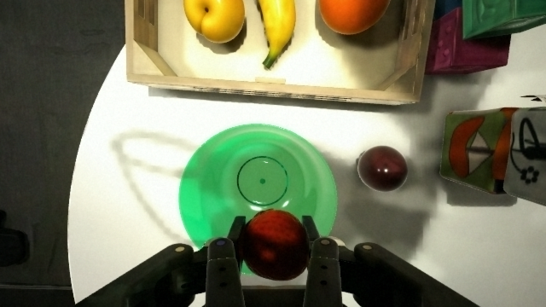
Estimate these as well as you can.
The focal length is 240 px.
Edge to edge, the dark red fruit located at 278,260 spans 4 cm.
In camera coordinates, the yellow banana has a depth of 25 cm.
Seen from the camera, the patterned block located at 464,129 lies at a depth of 26 cm.
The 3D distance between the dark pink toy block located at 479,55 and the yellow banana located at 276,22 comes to 20 cm.
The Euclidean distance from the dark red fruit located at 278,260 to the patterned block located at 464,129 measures 25 cm.
